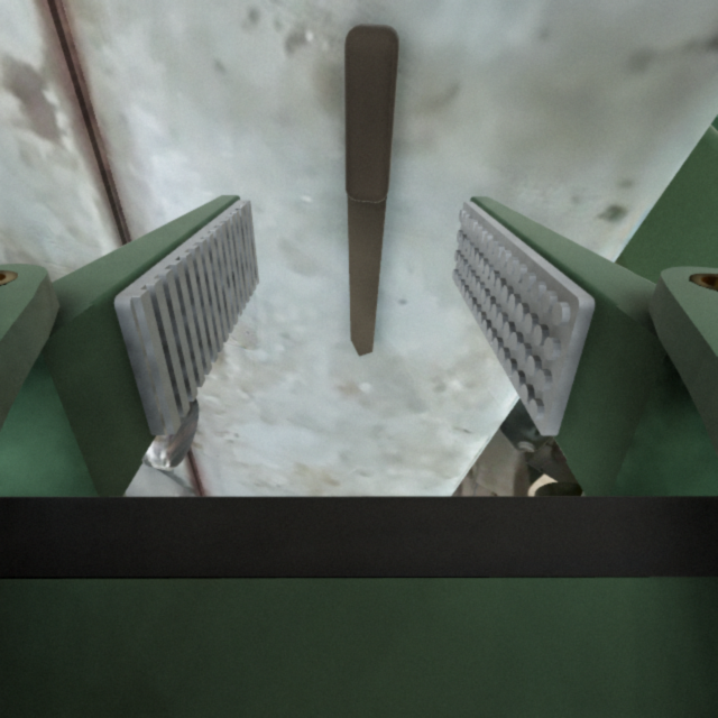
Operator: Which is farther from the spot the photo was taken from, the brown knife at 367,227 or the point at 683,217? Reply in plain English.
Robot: As for the brown knife at 367,227 and the point at 683,217, the farther away is the point at 683,217.
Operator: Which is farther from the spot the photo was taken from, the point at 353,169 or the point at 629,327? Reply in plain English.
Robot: As for the point at 353,169 and the point at 629,327, the farther away is the point at 353,169.
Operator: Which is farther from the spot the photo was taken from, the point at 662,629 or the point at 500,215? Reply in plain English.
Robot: As for the point at 662,629 and the point at 500,215, the farther away is the point at 500,215.
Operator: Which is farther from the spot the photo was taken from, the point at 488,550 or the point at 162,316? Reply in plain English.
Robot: As for the point at 488,550 and the point at 162,316, the farther away is the point at 162,316.
